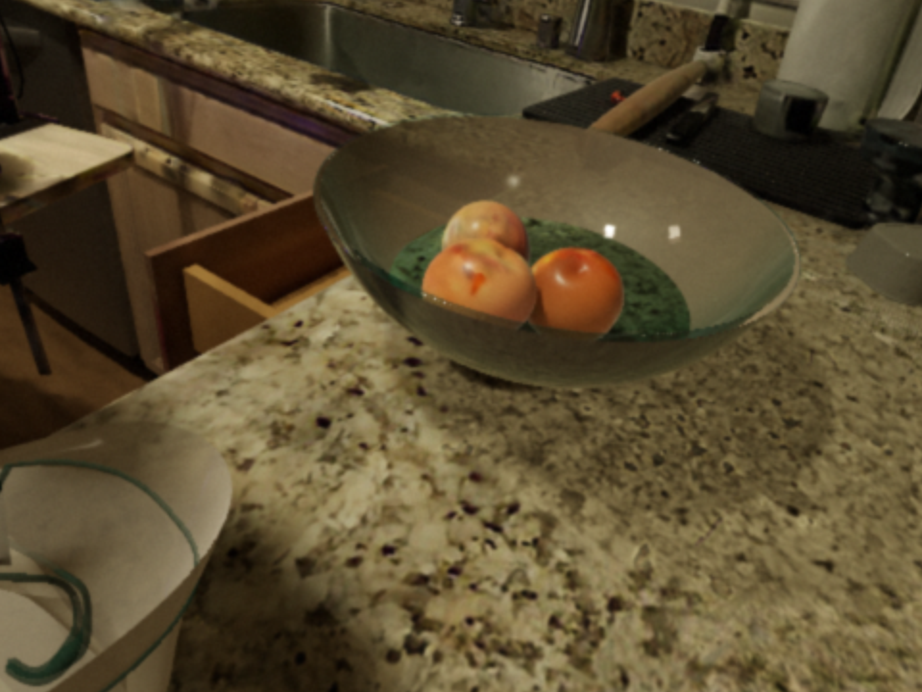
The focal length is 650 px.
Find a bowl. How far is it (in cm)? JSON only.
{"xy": [387, 229], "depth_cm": 44.3}
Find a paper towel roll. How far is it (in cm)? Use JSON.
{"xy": [873, 25], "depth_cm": 87.0}
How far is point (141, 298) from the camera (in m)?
1.361
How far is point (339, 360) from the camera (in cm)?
39.7
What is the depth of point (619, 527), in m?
0.319
